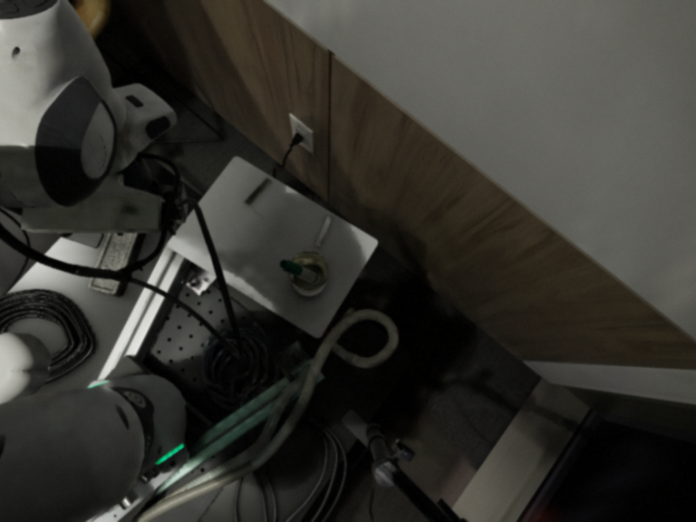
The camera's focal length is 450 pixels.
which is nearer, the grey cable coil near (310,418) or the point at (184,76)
grey cable coil near (310,418)
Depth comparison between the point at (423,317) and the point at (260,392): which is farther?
point at (423,317)
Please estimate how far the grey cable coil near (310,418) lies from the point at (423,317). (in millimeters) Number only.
972
